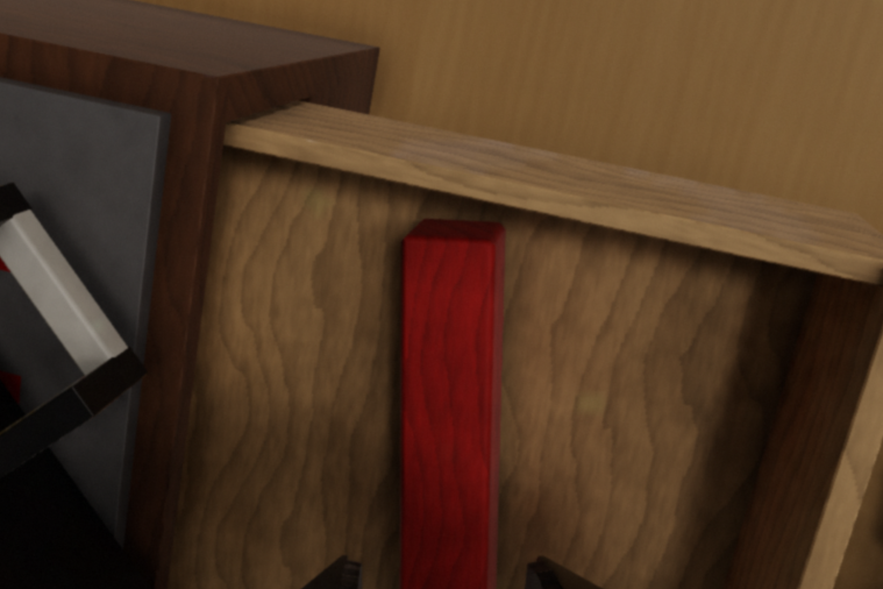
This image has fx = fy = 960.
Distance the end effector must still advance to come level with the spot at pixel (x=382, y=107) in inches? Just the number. 4
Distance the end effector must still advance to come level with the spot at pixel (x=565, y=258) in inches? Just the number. 1
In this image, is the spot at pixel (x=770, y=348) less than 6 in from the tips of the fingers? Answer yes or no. Yes.
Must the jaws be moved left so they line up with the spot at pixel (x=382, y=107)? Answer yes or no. Yes.
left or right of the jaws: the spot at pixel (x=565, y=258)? right
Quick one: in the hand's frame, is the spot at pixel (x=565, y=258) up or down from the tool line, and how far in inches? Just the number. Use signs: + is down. -2
